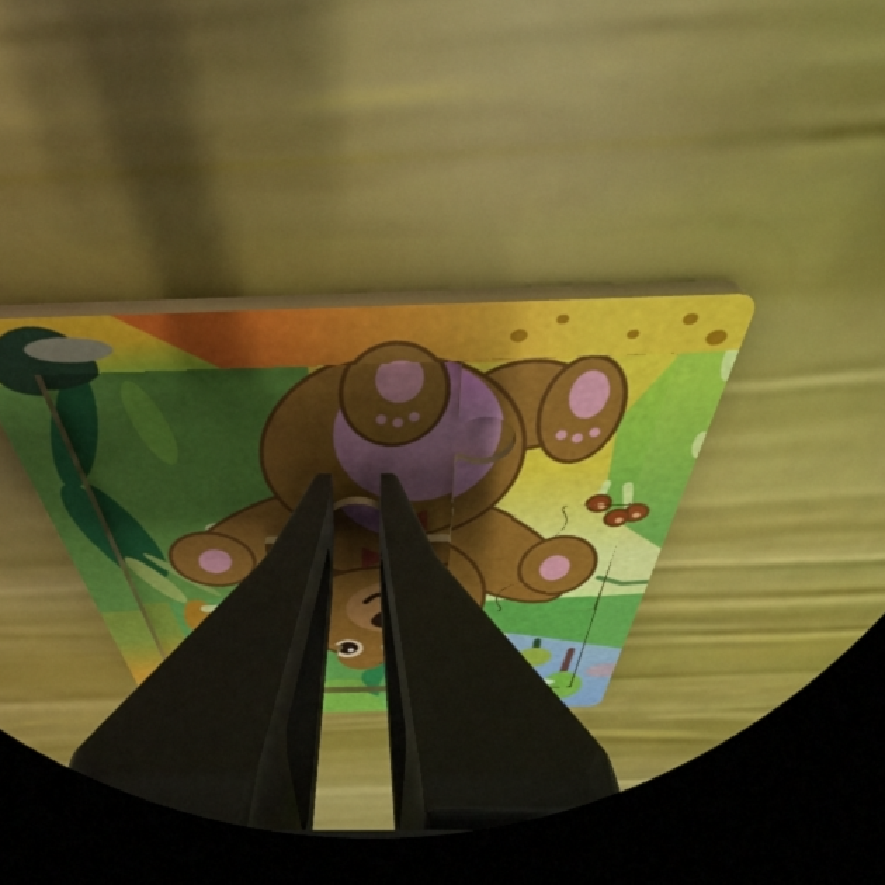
How far away along the pointing direction is the teddy bear puzzle board at (217, 384) from the gripper fingertips?
[A] 0.020 meters
[B] 0.010 meters
Answer: B
Figure out whether the teddy bear puzzle board at (217, 384) lies left or right of the hand.
[A] left
[B] right
Answer: A
